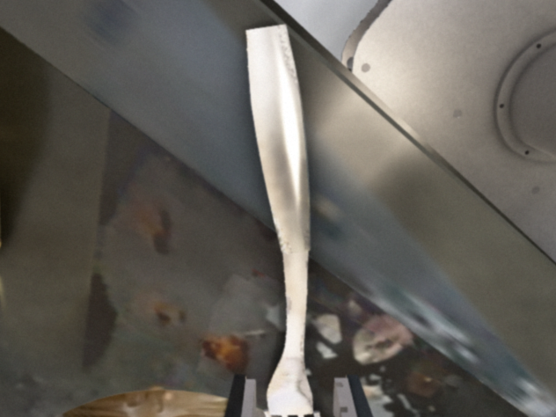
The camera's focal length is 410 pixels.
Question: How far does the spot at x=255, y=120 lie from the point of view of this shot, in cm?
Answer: Roughly 12 centimeters.

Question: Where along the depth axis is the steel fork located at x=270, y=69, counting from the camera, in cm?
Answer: Roughly 11 centimeters.

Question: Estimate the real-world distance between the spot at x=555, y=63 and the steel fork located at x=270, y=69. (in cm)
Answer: Roughly 57 centimeters.

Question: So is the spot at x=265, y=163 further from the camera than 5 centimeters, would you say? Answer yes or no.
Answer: Yes.

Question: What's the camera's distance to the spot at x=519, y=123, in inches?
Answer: Roughly 23 inches.

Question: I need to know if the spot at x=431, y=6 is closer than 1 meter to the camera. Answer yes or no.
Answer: Yes.

